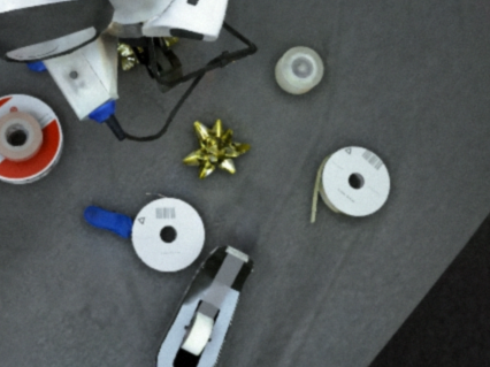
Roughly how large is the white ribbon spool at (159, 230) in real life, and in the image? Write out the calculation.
True span: about 8.2 cm
Edges: (135, 218), (201, 251)
Apparent span = sqrt((201 - 135)^2 + (251 - 218)^2) = 74 px
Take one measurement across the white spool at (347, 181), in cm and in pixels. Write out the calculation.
True span: about 8.9 cm
Edges: (315, 186), (388, 177)
Apparent span = sqrt((388 - 315)^2 + (186 - 177)^2) = 74 px
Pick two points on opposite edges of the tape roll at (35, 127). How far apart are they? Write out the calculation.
True span: about 5.5 cm
Edges: (17, 111), (17, 161)
Apparent span = 161 - 111 = 50 px
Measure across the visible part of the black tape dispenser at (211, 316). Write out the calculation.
True span: about 6.0 cm
Edges: (178, 304), (231, 324)
Apparent span = sqrt((231 - 178)^2 + (324 - 304)^2) = 57 px
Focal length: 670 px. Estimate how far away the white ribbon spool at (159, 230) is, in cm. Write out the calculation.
Distance from the camera = focal length * true span / apparent span = 670 * 8.2 / 74 = 74.2 cm
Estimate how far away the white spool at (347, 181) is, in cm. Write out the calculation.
Distance from the camera = focal length * true span / apparent span = 670 * 8.9 / 74 = 80.6 cm
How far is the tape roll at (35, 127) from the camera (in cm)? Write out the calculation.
Distance from the camera = focal length * true span / apparent span = 670 * 5.5 / 50 = 73.7 cm
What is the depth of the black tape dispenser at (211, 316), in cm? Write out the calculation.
Distance from the camera = focal length * true span / apparent span = 670 * 6.0 / 57 = 70.5 cm
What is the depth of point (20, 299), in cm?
74.6
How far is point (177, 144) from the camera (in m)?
0.80
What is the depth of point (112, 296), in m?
0.76
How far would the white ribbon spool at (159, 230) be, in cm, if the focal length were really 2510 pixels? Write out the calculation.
Distance from the camera = focal length * true span / apparent span = 2510 * 8.2 / 74 = 278.1 cm
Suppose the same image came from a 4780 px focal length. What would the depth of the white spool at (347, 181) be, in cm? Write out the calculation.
Distance from the camera = focal length * true span / apparent span = 4780 * 8.9 / 74 = 574.9 cm
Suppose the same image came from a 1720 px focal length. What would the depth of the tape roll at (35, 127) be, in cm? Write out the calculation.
Distance from the camera = focal length * true span / apparent span = 1720 * 5.5 / 50 = 189.2 cm
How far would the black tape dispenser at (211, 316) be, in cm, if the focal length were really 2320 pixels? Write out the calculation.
Distance from the camera = focal length * true span / apparent span = 2320 * 6.0 / 57 = 244.2 cm
